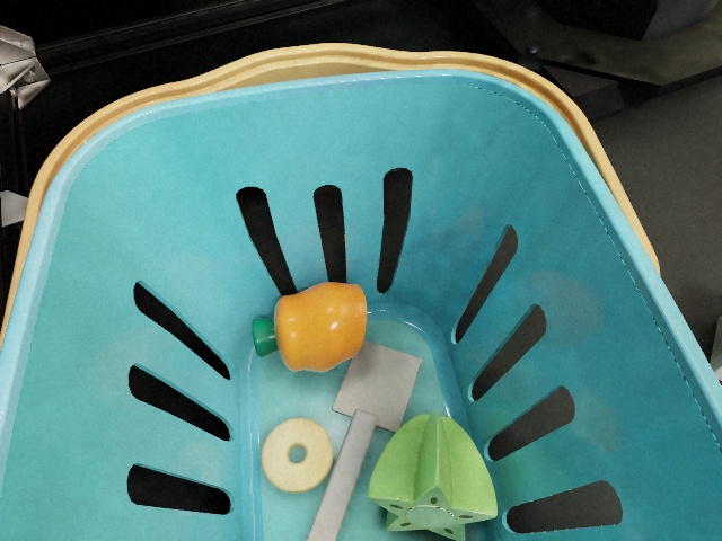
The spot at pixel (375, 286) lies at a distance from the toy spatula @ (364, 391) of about 53 mm.
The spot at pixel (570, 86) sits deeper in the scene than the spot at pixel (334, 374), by 50 mm.
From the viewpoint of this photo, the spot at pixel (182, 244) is 216 mm away.
